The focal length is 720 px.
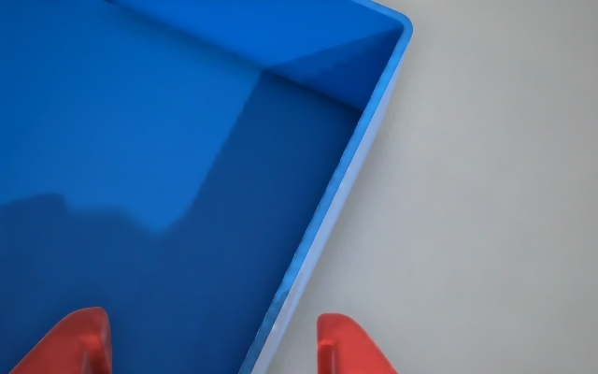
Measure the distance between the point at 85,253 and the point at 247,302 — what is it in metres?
0.037

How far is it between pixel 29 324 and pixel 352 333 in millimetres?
83

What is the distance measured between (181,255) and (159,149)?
25mm

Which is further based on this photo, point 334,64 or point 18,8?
point 18,8

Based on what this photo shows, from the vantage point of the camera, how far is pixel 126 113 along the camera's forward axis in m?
0.164

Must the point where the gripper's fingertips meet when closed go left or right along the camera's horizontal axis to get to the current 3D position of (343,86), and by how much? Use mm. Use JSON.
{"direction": "right", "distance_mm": 23}

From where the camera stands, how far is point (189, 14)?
159mm

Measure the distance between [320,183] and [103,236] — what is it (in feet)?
0.159

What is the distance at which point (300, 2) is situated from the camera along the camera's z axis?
0.134m

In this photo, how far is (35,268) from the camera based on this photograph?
154mm

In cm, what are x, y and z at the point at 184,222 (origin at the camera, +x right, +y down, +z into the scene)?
(-2.5, 0.8, 15.7)

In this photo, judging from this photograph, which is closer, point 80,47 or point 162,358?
point 162,358

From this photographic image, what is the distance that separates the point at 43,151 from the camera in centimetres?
16.2

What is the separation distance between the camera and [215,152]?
16.2 centimetres

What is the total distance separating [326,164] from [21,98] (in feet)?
0.236

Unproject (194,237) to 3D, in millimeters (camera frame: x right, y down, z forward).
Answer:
(-23, 11, 156)

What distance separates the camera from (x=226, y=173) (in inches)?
6.30

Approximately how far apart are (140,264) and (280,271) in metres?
0.030

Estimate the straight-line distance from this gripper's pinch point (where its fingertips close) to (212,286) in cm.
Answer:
4.6

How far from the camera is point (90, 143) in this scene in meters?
0.162

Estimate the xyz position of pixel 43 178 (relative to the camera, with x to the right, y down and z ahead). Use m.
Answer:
(-0.057, -0.002, 0.160)

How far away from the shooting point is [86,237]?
15.6cm

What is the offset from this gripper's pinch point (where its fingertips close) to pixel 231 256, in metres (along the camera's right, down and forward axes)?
(-0.001, -0.006, 0.048)
